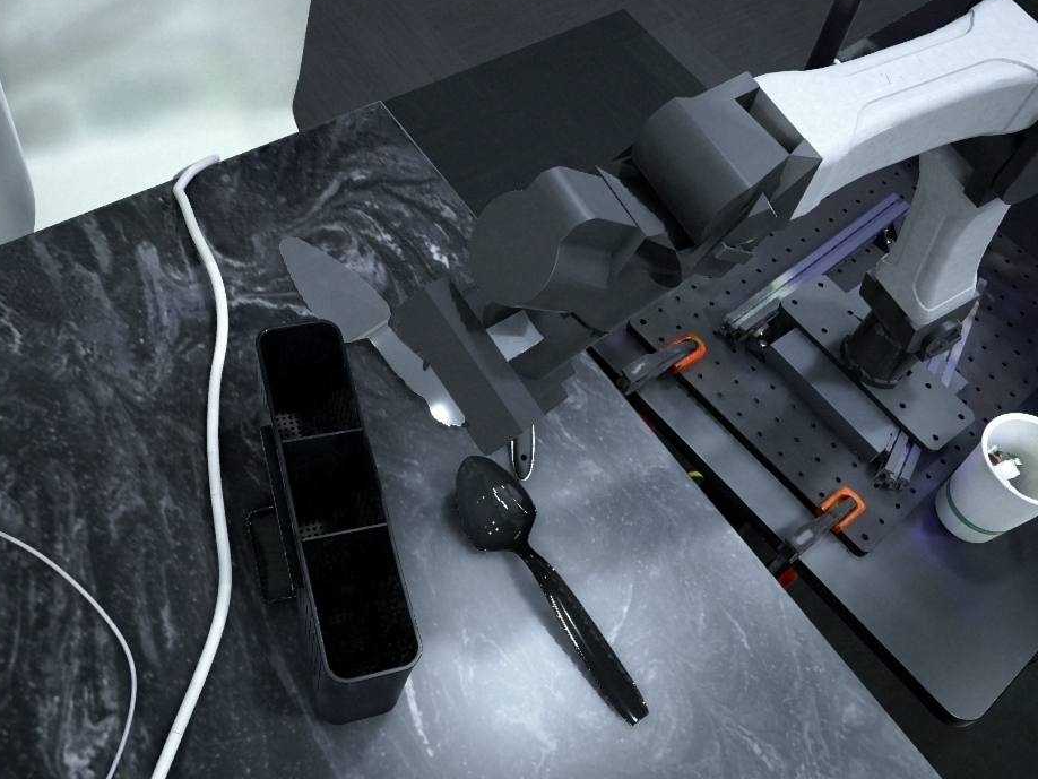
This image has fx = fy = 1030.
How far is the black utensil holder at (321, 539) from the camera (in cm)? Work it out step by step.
Actual size ~ 27.9 cm
Opposite edges: (266, 326), (367, 717)
Size in the image = sqrt((367 - 266)**2 + (717 - 326)**2) = 404 px
Distance = focal length * actual size / size in the image = 1030 * 27.9 / 404 = 71.1 cm
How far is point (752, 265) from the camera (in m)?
1.079
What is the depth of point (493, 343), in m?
0.541
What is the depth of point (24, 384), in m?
0.811
